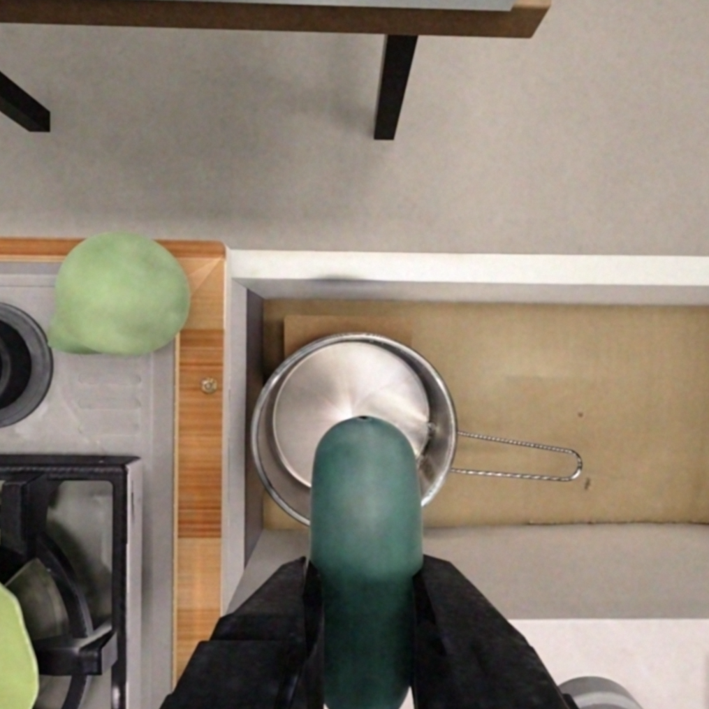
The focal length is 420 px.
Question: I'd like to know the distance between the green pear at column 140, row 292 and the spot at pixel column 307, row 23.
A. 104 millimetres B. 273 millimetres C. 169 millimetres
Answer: C. 169 millimetres

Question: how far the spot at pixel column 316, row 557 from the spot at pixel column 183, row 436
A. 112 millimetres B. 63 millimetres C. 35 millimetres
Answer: A. 112 millimetres

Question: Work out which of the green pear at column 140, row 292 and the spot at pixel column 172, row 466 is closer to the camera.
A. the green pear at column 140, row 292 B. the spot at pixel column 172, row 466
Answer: A. the green pear at column 140, row 292

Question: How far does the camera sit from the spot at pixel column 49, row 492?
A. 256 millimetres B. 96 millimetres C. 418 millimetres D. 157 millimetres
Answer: D. 157 millimetres

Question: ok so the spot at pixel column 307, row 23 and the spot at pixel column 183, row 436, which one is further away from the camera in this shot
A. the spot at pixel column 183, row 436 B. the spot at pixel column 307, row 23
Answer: B. the spot at pixel column 307, row 23

